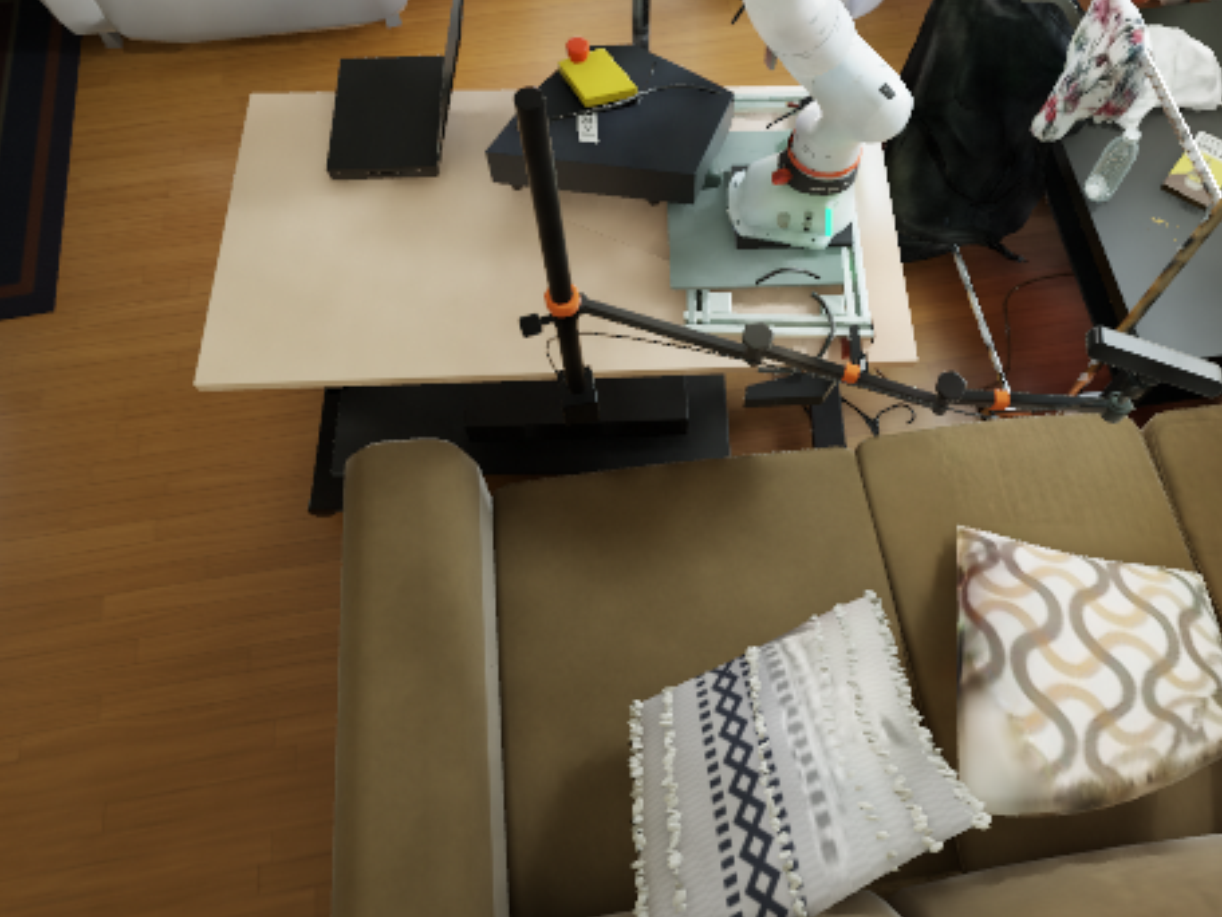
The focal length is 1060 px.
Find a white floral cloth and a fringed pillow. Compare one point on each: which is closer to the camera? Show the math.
White floral cloth: at (1118, 36), depth ~ 195.6 cm
Fringed pillow: at (791, 819), depth ~ 144.5 cm
Comparison: 144.5 < 195.6
Closer: fringed pillow
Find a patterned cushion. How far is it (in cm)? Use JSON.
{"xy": [1108, 650], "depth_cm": 164.8}
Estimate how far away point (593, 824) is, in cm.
168.0
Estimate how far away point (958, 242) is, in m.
2.60
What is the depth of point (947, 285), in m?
2.68
